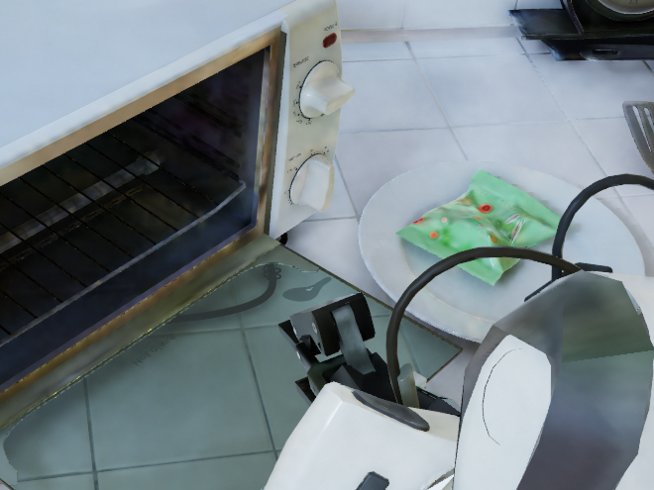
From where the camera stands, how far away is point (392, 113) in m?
1.093

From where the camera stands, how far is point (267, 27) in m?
0.791

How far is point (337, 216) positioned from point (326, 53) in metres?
0.169

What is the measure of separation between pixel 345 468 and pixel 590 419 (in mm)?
128

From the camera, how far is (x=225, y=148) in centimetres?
88.6

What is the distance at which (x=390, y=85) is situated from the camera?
3.698 feet

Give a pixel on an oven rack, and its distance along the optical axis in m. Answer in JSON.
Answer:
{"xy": [107, 277], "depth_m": 0.789}

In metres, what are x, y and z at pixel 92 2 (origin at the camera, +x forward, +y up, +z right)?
(0.792, 0.153, -0.148)

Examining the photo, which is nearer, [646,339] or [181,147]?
[646,339]

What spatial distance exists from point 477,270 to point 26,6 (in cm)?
36.1

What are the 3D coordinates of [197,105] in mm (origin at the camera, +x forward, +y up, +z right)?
(884, 98, -91)

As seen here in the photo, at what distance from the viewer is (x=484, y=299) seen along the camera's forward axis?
90.5 centimetres

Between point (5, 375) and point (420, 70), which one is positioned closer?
point (5, 375)

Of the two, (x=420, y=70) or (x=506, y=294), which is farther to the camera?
(x=420, y=70)

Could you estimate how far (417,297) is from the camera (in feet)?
2.893

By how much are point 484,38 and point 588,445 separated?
0.865 metres

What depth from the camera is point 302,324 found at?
2.027 feet

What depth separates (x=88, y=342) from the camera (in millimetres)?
801
